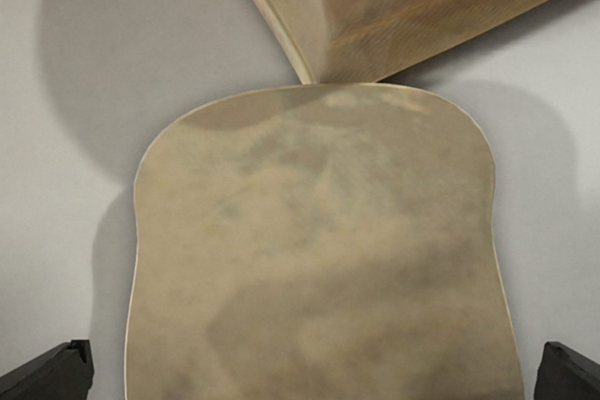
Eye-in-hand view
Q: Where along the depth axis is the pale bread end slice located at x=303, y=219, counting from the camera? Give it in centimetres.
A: 12.7 centimetres
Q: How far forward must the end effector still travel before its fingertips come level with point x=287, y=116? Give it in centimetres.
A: 5.6 centimetres
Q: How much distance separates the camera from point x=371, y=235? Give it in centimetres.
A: 12.5 centimetres
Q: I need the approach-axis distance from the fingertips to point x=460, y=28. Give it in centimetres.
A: 8.3 centimetres
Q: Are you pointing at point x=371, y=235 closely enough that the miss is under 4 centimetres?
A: yes
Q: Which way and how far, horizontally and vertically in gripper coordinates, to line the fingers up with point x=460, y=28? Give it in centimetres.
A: right: 4.7 centimetres, up: 5.7 centimetres
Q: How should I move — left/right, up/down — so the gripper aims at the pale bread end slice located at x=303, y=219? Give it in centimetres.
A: left: 0.3 centimetres, up: 1.3 centimetres
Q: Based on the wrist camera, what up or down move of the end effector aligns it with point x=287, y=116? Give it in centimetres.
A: up: 3.6 centimetres
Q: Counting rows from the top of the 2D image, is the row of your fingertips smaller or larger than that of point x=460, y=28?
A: larger
